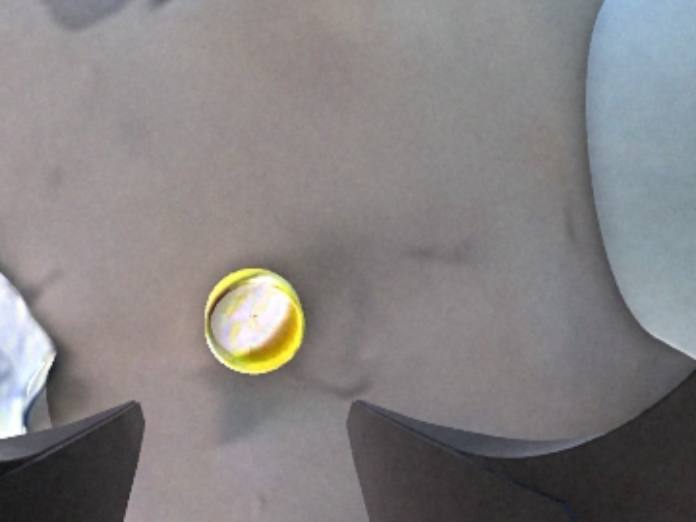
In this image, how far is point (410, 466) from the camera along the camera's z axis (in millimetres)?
82

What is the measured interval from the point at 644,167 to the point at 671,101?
0.106 ft

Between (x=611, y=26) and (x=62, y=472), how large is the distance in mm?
270

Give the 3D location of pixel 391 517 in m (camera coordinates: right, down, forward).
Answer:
(0.013, 0.059, 0.089)

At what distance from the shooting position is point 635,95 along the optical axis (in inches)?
6.17

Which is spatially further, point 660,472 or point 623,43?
point 623,43

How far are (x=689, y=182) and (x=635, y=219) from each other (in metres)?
0.042

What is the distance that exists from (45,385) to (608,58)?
0.309 m

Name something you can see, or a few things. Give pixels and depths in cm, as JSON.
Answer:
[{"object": "yellow cap", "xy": [258, 314], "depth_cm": 16.9}]

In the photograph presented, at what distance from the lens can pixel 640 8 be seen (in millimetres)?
149

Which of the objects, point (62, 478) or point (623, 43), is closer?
point (62, 478)

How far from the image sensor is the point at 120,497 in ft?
0.285

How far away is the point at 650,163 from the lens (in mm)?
154

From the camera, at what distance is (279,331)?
17.2 cm

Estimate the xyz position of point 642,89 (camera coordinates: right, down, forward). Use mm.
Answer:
(134, -68, 151)

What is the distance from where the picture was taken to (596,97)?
18.6 centimetres

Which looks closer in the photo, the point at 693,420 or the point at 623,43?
the point at 693,420

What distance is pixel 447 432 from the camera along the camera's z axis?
80 mm
